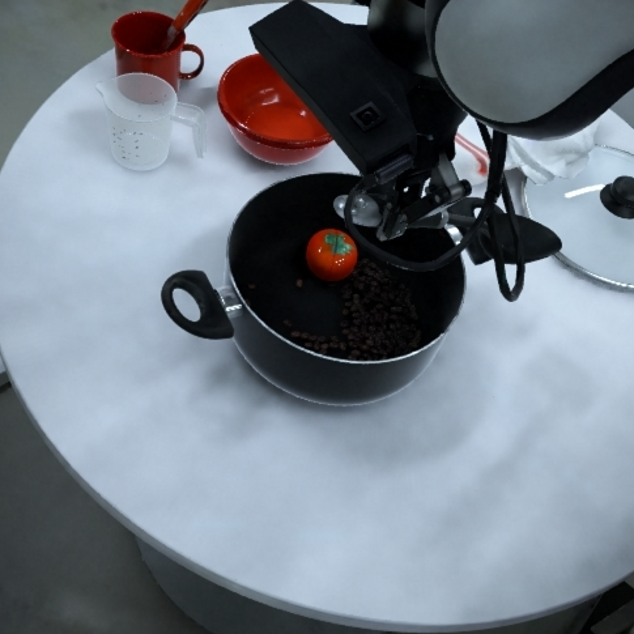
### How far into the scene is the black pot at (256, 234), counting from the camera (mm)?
955

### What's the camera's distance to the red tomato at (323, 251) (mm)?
949

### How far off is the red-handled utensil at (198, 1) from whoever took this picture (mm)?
1035

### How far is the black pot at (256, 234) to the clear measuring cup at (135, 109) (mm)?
236

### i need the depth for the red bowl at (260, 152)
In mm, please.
1037

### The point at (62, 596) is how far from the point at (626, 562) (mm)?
970

